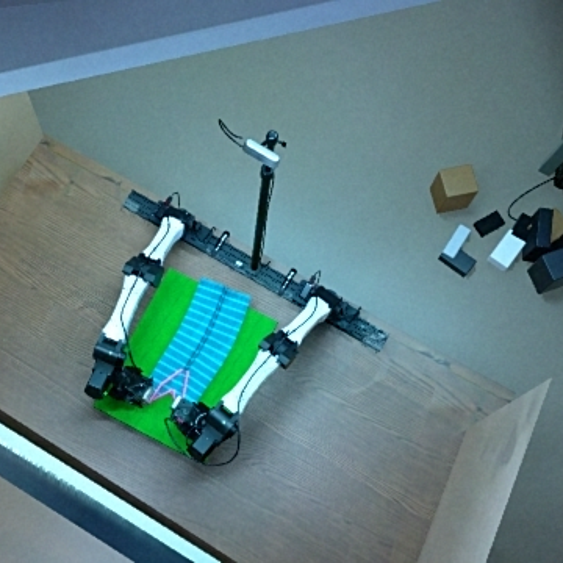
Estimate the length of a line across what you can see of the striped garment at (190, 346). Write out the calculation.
Actual size ~ 15.8 cm
Edges: (173, 337), (221, 362)
Size in pixels = sqrt((221 - 173)**2 + (362 - 337)**2) = 54 px
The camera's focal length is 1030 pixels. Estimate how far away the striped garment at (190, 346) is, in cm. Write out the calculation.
Distance from the camera = focal length * actual size / size in pixels = 1030 * 15.8 / 54 = 301.4 cm
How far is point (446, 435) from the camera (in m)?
2.985
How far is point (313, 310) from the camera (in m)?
2.889
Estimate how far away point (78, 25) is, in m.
1.133
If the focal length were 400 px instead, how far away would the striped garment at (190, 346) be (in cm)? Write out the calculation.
Distance from the camera = focal length * actual size / size in pixels = 400 * 15.8 / 54 = 117.0 cm
